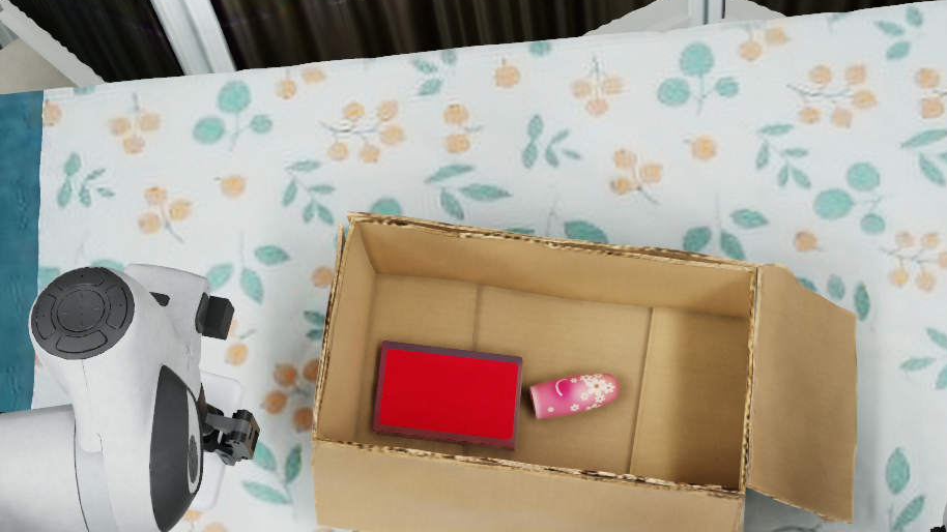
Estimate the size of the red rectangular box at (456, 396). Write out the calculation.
Physical size ≈ 12.8 cm
Edges: (377, 387), (519, 404)
Apparent size = √((519 − 377)² + (404 − 387)²) = 143 px
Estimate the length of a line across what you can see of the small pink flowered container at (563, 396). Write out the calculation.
Physical size ≈ 7.9 cm
Edges: (531, 403), (619, 385)
Apparent size = √((619 − 531)² + (403 − 385)²) = 90 px
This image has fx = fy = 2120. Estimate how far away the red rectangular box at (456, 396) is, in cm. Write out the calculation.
Distance from the camera = focal length × physical size / apparent size = 2120 × 12.8 / 143 = 189.8 cm
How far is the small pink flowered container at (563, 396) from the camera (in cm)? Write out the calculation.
Distance from the camera = focal length × physical size / apparent size = 2120 × 7.9 / 90 = 186.1 cm
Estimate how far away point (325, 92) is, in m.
2.016
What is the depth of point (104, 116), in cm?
202.1
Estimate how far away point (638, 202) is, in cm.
195.1
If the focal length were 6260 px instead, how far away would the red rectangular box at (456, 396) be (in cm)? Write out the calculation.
Distance from the camera = focal length × physical size / apparent size = 6260 × 12.8 / 143 = 560.3 cm
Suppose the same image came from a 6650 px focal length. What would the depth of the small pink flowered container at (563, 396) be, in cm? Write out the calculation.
Distance from the camera = focal length × physical size / apparent size = 6650 × 7.9 / 90 = 583.7 cm
